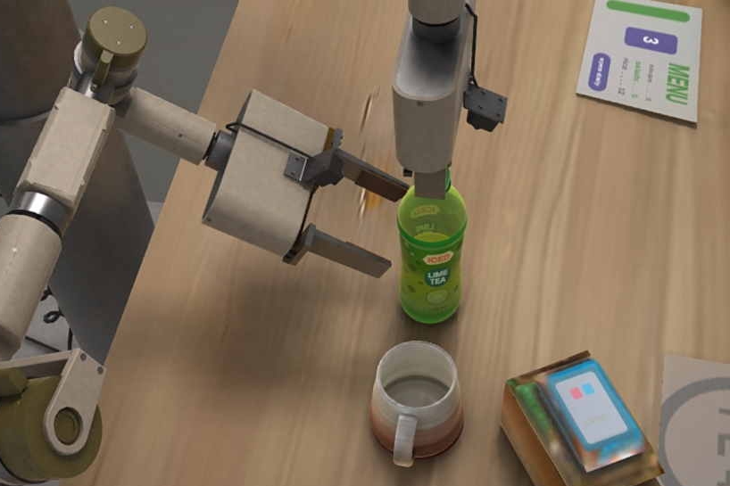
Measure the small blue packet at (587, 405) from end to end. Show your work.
Real size ≈ 9.6 cm
Endpoints: (564, 365), (618, 460)
Size in pixels = √((618 - 564)² + (460 - 365)²) = 109 px
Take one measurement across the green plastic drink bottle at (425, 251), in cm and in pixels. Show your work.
Real size ≈ 5.9 cm
Endpoints: (400, 252), (462, 250)
Size in pixels = √((462 - 400)² + (252 - 250)²) = 62 px
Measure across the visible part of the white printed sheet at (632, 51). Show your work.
Real size ≈ 13.4 cm
Endpoints: (586, 42), (699, 66)
Size in pixels = √((699 - 586)² + (66 - 42)²) = 116 px
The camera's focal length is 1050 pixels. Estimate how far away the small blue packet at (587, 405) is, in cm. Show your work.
Depth = focal length · real size / size in pixels = 1050 · 9.6 / 109 = 92.5 cm
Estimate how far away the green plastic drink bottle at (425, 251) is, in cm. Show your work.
Depth = focal length · real size / size in pixels = 1050 · 5.9 / 62 = 99.9 cm
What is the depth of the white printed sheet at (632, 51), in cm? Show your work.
Depth = focal length · real size / size in pixels = 1050 · 13.4 / 116 = 121.3 cm
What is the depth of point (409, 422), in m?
0.95
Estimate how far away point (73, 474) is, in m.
0.66
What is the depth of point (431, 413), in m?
0.95
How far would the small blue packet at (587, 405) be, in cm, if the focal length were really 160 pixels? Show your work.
Depth = focal length · real size / size in pixels = 160 · 9.6 / 109 = 14.1 cm
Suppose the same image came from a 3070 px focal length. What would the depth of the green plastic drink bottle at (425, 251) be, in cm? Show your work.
Depth = focal length · real size / size in pixels = 3070 · 5.9 / 62 = 292.1 cm
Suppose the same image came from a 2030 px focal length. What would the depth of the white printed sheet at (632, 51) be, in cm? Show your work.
Depth = focal length · real size / size in pixels = 2030 · 13.4 / 116 = 234.5 cm
